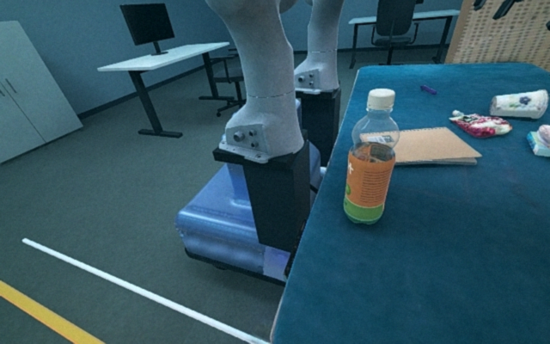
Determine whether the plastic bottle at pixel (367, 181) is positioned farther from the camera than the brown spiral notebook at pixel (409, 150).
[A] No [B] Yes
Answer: [A] No
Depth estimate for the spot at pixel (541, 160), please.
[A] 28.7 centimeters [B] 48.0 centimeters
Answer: [B] 48.0 centimeters
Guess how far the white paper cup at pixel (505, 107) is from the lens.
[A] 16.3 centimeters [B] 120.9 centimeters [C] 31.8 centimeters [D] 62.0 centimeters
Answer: [D] 62.0 centimeters
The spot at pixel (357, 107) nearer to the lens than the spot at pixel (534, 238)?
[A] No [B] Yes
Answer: [A] No
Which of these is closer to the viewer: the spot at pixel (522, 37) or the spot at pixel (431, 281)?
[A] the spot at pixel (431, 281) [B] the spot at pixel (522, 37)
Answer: [A] the spot at pixel (431, 281)
